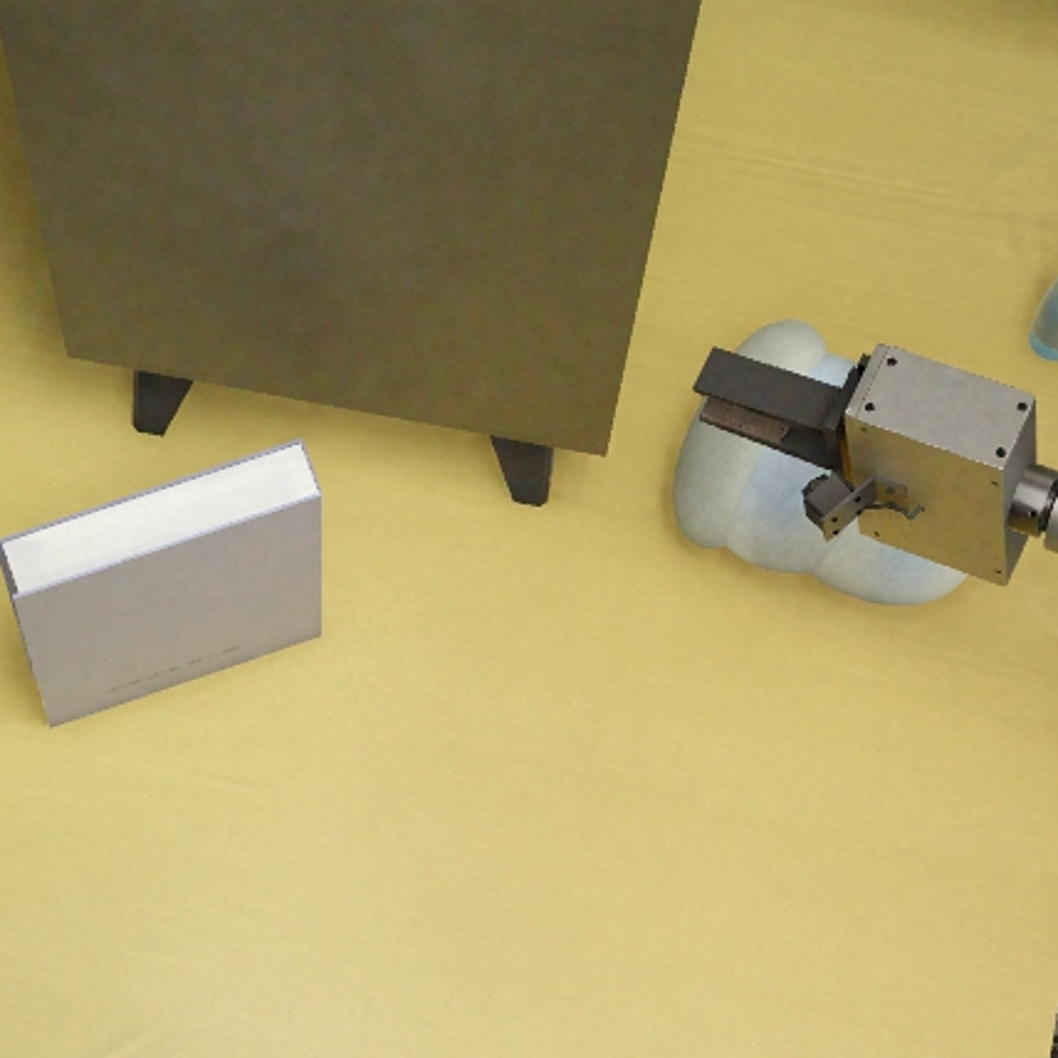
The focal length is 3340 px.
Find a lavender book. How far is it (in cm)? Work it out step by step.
Pixel: (258, 577)
Opposite edges: (19, 635), (321, 534)
Size in the image = sqrt((321 - 19)^2 + (635 - 534)^2) = 318 px
Actual size ≈ 17.2 cm
Distance from the camera = focal length * actual size / size in the image = 3340 * 17.2 / 318 = 180.7 cm
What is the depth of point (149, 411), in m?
2.007
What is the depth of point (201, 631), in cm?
189.5
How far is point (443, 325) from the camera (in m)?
1.762
